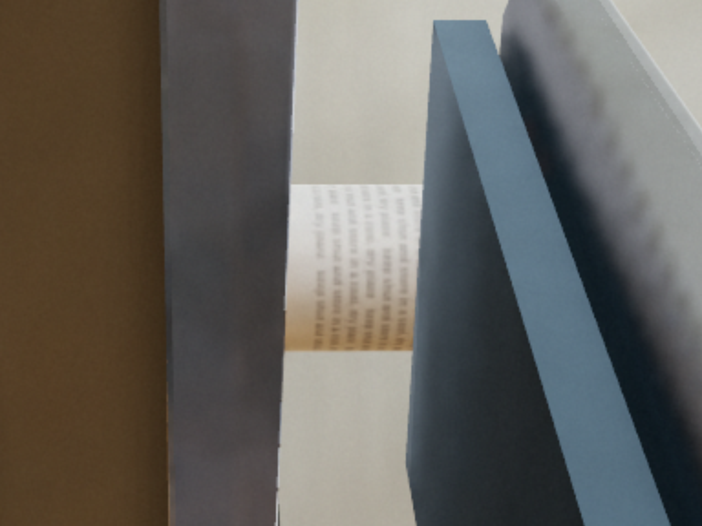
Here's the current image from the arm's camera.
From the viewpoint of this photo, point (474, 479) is 2.5 in away.
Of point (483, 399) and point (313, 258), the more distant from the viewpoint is point (313, 258).
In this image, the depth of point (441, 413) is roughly 2.8 in.
